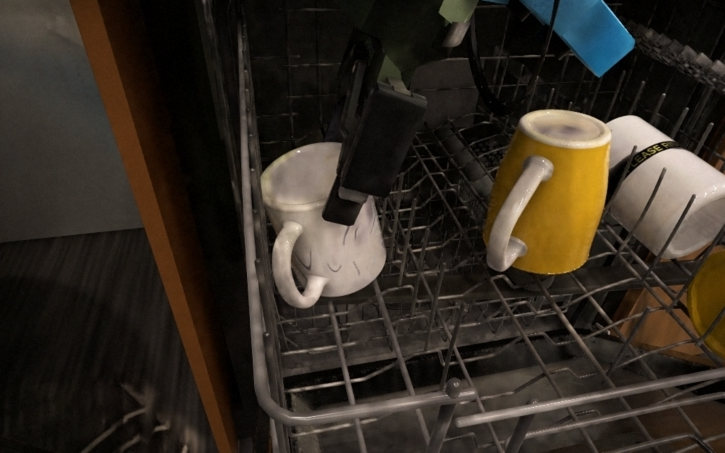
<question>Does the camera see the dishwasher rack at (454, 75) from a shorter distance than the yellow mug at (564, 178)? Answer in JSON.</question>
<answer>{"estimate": false}</answer>
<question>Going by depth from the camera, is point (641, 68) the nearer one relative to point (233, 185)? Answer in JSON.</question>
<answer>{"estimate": false}</answer>
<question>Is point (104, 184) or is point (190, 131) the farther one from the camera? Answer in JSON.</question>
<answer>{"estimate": "point (104, 184)"}</answer>
